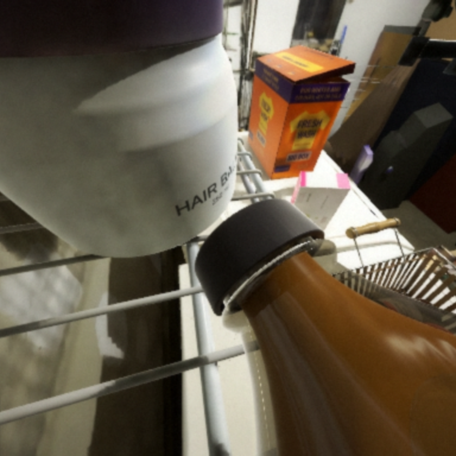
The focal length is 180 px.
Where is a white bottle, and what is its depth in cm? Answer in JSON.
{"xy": [126, 158], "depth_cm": 4.8}
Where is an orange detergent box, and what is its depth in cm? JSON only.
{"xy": [286, 131], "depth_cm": 51.0}
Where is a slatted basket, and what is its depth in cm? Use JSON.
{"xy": [372, 229], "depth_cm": 32.9}
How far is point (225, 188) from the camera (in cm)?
8.5
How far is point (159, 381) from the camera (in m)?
0.81
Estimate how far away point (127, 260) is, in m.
0.69
